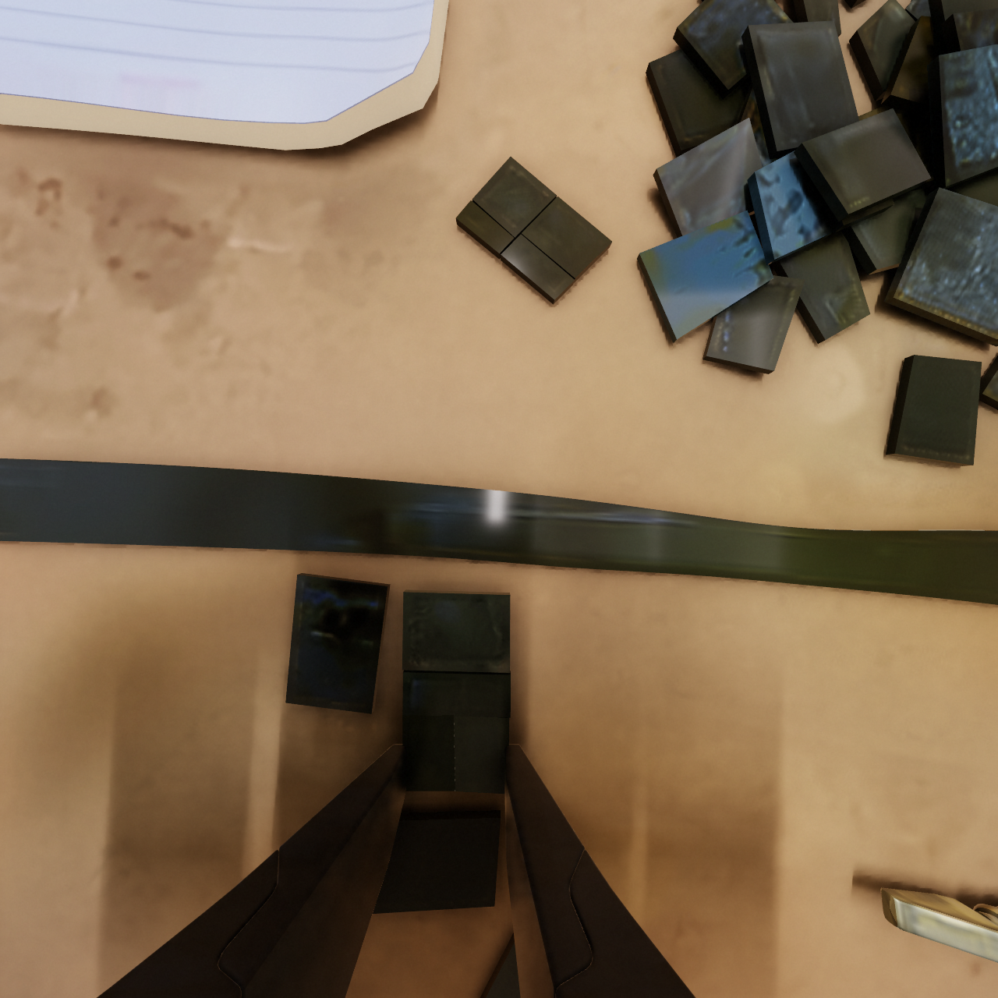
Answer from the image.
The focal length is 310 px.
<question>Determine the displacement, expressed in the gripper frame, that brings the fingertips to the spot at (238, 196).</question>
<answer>left 2.6 inches, up 6.5 inches, forward 0.2 inches</answer>
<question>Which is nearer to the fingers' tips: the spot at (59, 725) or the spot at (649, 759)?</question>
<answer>the spot at (649, 759)</answer>
